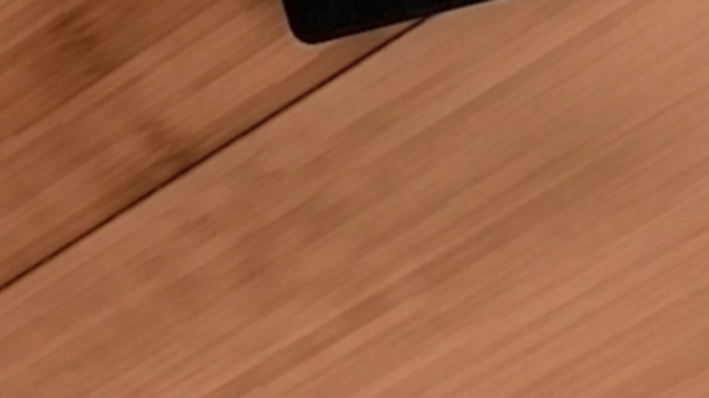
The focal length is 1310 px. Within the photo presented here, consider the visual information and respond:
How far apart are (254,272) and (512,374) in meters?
0.064

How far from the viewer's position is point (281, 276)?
295mm

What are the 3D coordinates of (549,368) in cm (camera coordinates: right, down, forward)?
(4.5, 3.9, 29.9)

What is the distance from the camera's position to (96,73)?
28.2 centimetres

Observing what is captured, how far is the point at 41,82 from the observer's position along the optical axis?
28.3cm

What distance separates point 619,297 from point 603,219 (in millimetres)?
19

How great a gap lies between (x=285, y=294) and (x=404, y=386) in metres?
0.035

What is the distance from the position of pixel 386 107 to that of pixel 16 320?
0.098m

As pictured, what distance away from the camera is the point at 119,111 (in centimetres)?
28.4

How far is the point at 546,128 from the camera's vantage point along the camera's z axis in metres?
0.282

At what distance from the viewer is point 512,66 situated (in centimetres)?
27.8

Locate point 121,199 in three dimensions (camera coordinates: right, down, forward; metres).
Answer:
(-0.051, 0.000, 0.290)

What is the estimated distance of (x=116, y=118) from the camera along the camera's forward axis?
0.285 metres

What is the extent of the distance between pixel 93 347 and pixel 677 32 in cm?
14.8

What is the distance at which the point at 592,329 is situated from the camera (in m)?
0.296

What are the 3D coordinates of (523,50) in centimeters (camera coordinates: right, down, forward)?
(3.6, -3.1, 27.7)

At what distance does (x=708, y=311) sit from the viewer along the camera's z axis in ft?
0.963

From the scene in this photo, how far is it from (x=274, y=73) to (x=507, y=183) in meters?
0.056
